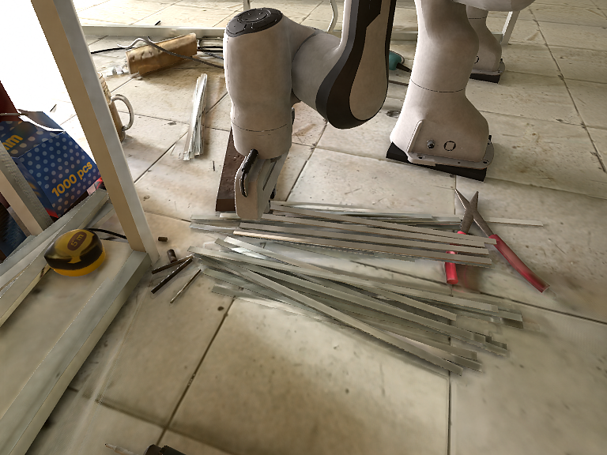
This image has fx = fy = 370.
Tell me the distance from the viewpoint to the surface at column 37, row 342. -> 452 millimetres
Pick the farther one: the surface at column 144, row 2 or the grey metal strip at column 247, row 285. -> The surface at column 144, row 2
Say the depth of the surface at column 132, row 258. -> 548 millimetres
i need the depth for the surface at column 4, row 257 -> 572 millimetres
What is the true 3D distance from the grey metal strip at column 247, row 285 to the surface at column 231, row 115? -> 248 millimetres
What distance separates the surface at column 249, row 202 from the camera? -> 522 millimetres
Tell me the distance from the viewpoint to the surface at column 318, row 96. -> 465 millimetres
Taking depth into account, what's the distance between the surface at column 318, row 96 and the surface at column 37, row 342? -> 462 millimetres
